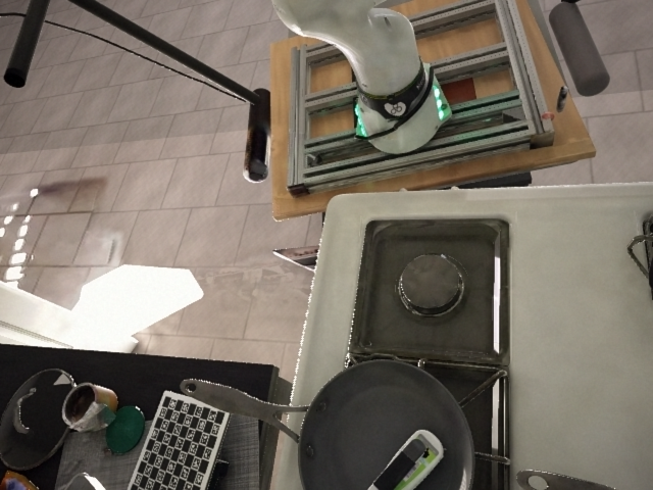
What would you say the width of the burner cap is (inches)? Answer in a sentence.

For the burner cap, the width is 3.3 inches.

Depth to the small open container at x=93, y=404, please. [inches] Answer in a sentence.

The small open container at x=93, y=404 is at a depth of 36.1 inches.

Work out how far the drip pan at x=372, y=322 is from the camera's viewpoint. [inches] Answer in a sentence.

From the lens, the drip pan at x=372, y=322 is about 28.6 inches away.

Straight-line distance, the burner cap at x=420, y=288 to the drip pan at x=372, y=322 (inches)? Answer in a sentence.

The direct distance between the burner cap at x=420, y=288 and the drip pan at x=372, y=322 works out to 3.6 inches.

